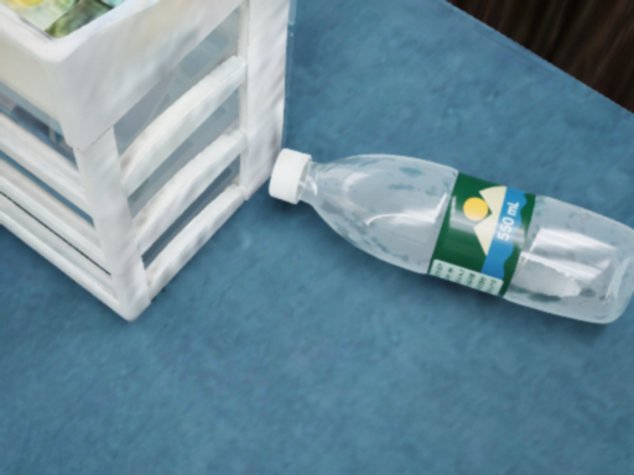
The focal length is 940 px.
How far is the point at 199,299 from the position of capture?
579mm

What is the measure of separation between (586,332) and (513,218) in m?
0.096

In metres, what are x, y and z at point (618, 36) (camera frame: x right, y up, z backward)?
(0.326, 0.218, -1.013)

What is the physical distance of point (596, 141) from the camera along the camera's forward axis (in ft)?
2.115

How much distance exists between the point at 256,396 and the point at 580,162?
272 millimetres

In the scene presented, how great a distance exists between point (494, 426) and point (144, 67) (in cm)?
29.3

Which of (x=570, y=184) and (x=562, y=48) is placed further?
(x=562, y=48)

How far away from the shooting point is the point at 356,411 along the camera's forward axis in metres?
0.550

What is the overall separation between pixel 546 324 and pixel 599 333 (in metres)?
0.033

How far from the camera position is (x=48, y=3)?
16.47 inches

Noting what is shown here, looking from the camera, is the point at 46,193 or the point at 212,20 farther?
the point at 46,193

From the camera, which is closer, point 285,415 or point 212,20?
point 212,20

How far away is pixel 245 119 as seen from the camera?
0.541m

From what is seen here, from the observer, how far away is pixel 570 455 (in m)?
0.543

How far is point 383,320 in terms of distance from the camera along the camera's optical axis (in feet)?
1.894

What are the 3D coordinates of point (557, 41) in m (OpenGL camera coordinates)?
(0.272, 0.221, -1.057)

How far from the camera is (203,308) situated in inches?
22.69
